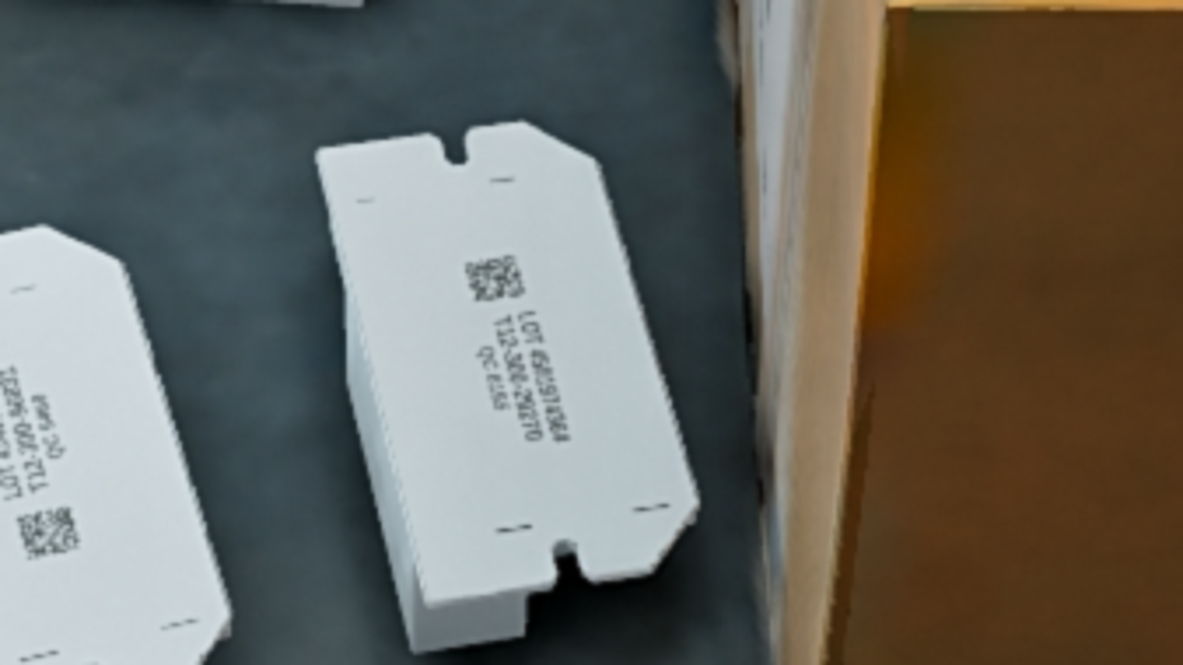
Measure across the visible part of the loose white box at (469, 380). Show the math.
Physical size ≈ 4.5 cm
Edges: (353, 408), (650, 337)
Apparent size = √((650 − 353)² + (408 − 337)²) = 305 px
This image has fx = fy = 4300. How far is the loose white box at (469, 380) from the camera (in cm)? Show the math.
Depth = focal length × physical size / apparent size = 4300 × 4.5 / 305 = 63.4 cm
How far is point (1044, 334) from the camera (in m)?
0.490
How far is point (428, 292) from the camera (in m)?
0.607
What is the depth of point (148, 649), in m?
0.564
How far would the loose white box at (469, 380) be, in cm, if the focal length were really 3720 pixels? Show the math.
Depth = focal length × physical size / apparent size = 3720 × 4.5 / 305 = 54.9 cm
